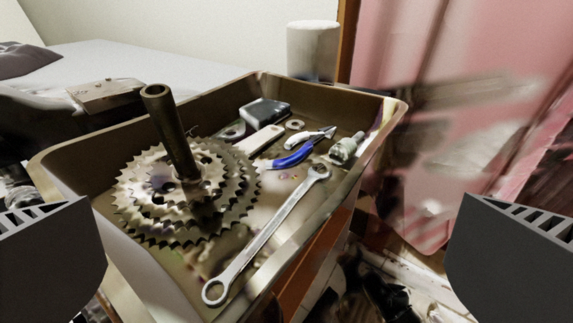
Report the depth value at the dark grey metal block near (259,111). Close to 16.5 inches.
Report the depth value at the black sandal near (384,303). Close to 32.3 inches.
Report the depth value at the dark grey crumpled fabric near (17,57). Close to 30.9 inches.
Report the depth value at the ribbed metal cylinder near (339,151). Close to 12.2 inches.
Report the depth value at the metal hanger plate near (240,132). Close to 15.7 inches.
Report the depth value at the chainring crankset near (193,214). Close to 9.4 inches.
